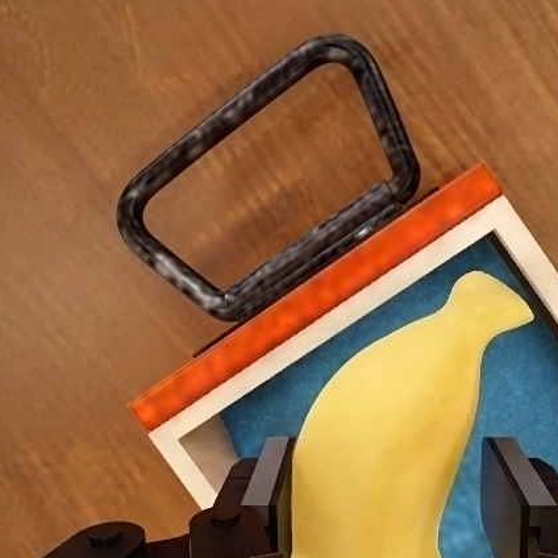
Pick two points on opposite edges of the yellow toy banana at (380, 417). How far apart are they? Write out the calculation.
Real size ≈ 3.3 cm
Edge pixels: (318, 395), (464, 447)
Apparent size = sqrt((464 - 318)^2 + (447 - 395)^2) = 155 px
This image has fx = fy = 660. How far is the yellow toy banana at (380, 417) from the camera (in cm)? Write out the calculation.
Distance = focal length * real size / apparent size = 660 * 3.3 / 155 = 14.1 cm
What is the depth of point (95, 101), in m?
0.255
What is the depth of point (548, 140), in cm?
23.5
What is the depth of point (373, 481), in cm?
13.2
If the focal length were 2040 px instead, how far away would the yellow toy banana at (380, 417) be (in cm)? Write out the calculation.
Distance = focal length * real size / apparent size = 2040 * 3.3 / 155 = 43.4 cm
